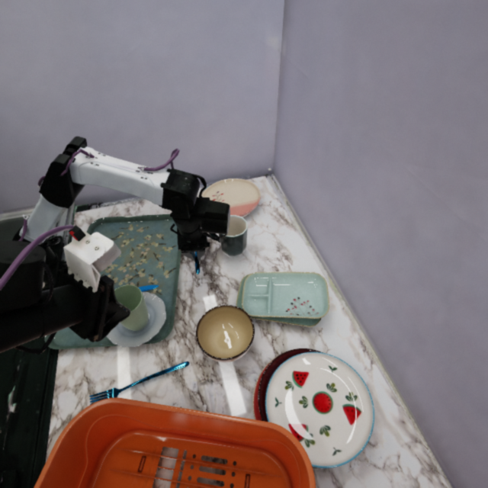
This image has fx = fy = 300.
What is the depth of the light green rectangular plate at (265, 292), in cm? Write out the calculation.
Physical size ≈ 21.7 cm
Edge pixels: (242, 293), (328, 295)
Apparent size = √((328 − 242)² + (295 − 293)²) = 86 px
Distance from the camera = focal length × physical size / apparent size = 300 × 21.7 / 86 = 75.7 cm
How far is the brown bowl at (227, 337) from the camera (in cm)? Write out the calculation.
Physical size ≈ 13.1 cm
Edge pixels: (196, 333), (254, 333)
Apparent size = 254 − 196 = 58 px
Distance from the camera = focal length × physical size / apparent size = 300 × 13.1 / 58 = 67.8 cm
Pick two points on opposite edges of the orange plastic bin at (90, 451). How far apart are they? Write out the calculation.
Physical size ≈ 36.5 cm
Edge pixels: (55, 442), (300, 442)
Apparent size = 300 − 55 = 245 px
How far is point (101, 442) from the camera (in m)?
0.534
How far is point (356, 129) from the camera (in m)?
0.611
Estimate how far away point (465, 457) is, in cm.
50.0
